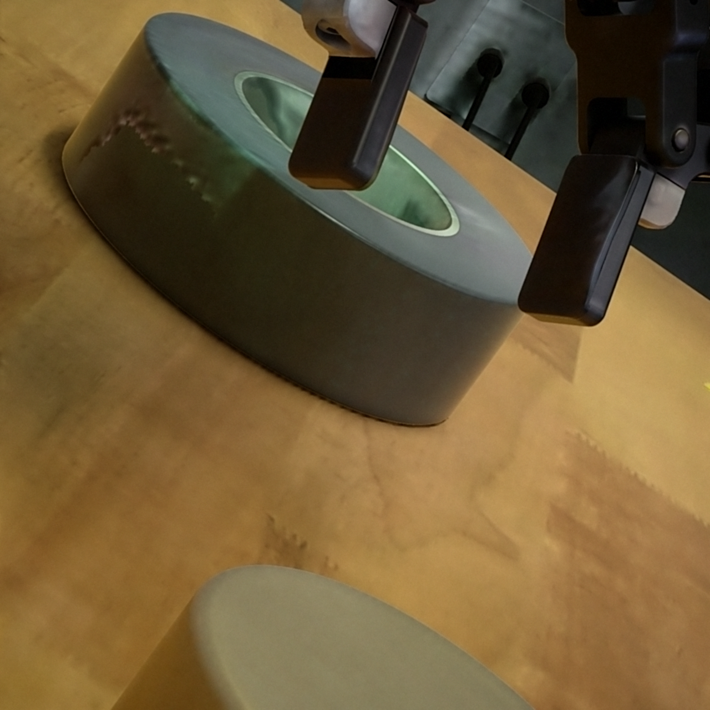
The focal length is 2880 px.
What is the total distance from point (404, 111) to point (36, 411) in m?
0.490

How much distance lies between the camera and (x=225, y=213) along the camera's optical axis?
788mm

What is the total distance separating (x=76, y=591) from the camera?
612 millimetres

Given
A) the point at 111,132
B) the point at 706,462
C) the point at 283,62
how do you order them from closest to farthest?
the point at 111,132
the point at 283,62
the point at 706,462

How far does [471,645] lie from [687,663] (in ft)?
0.350

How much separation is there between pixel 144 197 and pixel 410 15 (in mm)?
235

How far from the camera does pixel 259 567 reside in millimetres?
496

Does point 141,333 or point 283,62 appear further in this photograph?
point 283,62

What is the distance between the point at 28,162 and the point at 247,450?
13.4 centimetres

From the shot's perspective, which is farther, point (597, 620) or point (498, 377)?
point (498, 377)

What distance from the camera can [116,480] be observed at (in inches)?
26.51

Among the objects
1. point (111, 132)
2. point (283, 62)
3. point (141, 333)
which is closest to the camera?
point (141, 333)

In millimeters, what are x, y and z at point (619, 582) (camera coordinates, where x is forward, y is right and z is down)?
(827, 76, 65)

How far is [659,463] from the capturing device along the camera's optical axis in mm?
950

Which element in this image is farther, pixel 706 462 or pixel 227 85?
pixel 706 462

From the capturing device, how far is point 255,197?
2.574 feet

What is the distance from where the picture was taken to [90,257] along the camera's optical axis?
2.589ft

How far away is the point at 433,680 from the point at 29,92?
416mm

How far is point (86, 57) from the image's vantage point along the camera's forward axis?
94.6 cm

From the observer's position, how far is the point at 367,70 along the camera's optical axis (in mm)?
588

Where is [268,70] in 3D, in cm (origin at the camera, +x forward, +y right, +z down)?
(87.3, -2.6, -8.6)

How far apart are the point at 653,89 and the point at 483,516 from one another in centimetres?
21.4

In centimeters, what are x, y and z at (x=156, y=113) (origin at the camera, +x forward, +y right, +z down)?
(80.2, -5.5, -6.7)
